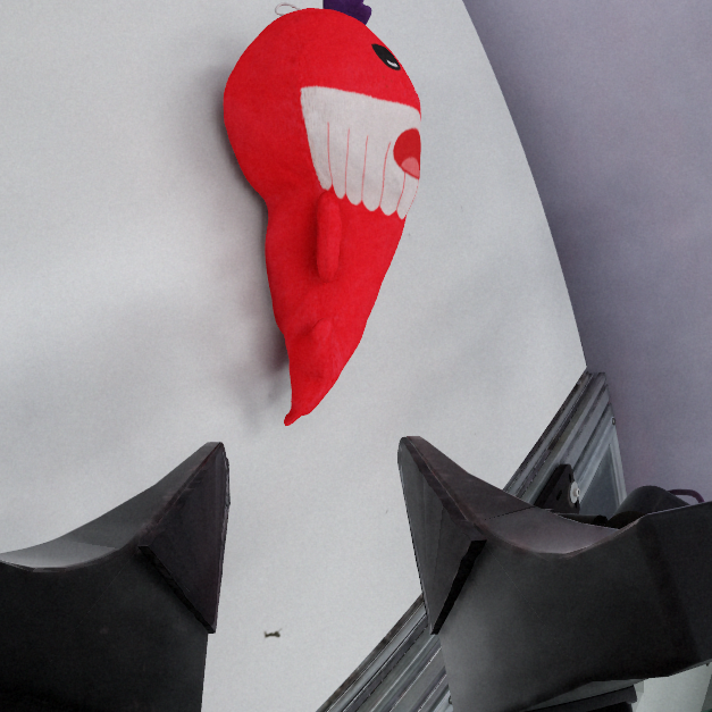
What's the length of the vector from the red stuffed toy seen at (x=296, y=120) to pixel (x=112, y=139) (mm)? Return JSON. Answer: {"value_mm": 95}
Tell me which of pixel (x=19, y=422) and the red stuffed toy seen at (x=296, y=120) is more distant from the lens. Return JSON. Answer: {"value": "red stuffed toy seen at (x=296, y=120)"}
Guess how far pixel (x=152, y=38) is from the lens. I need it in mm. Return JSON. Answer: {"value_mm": 262}
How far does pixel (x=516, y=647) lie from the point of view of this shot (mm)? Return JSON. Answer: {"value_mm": 66}
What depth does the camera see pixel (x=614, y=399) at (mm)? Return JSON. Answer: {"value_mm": 727}
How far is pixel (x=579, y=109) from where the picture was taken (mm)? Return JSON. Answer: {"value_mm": 592}
